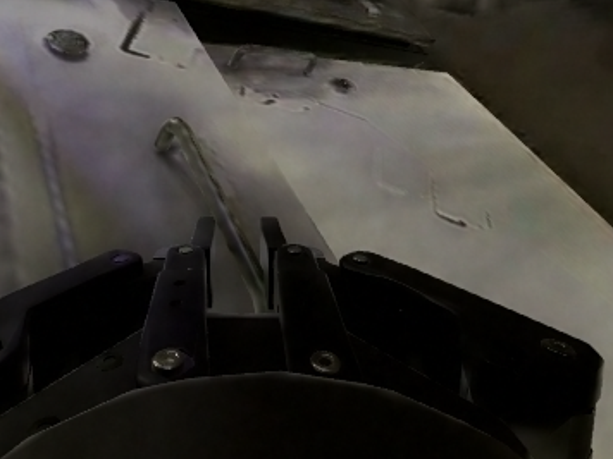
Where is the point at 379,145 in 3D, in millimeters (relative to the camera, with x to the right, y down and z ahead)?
(67, -93, 414)

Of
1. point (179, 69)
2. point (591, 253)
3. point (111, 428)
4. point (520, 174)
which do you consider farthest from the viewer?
point (520, 174)

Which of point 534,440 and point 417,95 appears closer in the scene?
point 534,440

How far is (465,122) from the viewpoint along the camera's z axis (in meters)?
0.585

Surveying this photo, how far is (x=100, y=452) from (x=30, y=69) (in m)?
0.219

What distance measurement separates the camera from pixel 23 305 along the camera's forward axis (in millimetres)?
83

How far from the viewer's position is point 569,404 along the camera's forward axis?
88 mm

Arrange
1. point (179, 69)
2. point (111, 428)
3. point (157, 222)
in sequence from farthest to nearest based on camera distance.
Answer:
point (179, 69) > point (157, 222) > point (111, 428)

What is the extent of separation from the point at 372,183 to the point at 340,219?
2.82 inches

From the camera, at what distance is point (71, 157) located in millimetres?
163

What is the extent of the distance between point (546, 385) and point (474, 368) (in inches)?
0.42

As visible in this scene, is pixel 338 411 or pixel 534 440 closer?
pixel 338 411

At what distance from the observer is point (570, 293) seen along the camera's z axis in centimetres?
44.2

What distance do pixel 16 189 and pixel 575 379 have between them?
0.580ft

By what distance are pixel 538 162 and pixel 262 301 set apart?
60.9cm

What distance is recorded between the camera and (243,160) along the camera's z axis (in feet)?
0.752

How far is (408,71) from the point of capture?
1.973 feet

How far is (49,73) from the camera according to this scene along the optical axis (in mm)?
178

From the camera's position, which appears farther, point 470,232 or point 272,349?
point 470,232

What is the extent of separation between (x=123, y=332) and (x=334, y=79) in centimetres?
40.6

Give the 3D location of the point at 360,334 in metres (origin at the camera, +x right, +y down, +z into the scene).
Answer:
(0.012, 0.026, 0.126)

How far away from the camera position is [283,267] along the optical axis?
11.5 centimetres

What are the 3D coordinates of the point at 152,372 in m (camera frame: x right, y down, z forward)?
(-0.025, 0.021, 0.065)
